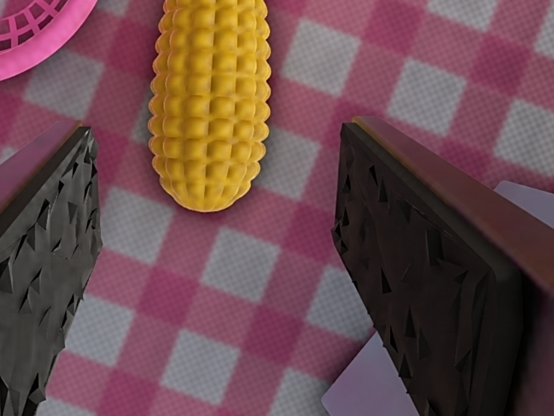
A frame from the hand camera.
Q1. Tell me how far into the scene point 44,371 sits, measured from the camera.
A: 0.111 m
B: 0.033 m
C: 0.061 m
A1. C

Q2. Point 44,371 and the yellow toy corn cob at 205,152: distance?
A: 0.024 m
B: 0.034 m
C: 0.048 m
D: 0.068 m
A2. D

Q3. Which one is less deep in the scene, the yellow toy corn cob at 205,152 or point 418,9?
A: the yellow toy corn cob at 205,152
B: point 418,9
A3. A

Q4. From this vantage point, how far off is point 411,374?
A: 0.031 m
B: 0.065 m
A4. B

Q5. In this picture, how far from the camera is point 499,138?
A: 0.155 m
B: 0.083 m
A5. A

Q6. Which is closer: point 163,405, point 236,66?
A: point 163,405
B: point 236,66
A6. B

